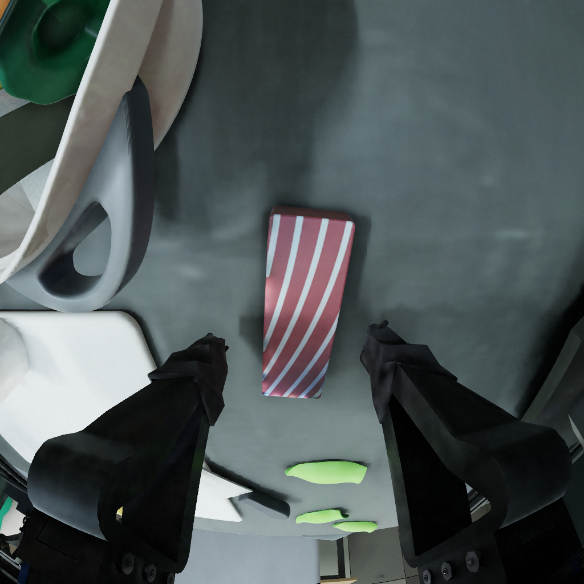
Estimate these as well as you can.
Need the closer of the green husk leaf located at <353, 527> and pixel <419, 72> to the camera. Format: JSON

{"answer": "pixel <419, 72>"}

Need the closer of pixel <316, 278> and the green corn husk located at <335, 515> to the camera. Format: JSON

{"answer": "pixel <316, 278>"}

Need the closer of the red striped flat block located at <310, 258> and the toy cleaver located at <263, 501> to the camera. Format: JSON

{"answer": "red striped flat block"}

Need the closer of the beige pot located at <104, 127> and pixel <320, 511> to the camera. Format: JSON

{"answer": "beige pot located at <104, 127>"}

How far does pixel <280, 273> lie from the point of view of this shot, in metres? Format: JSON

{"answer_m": 0.088}

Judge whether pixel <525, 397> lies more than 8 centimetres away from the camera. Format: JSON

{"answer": true}

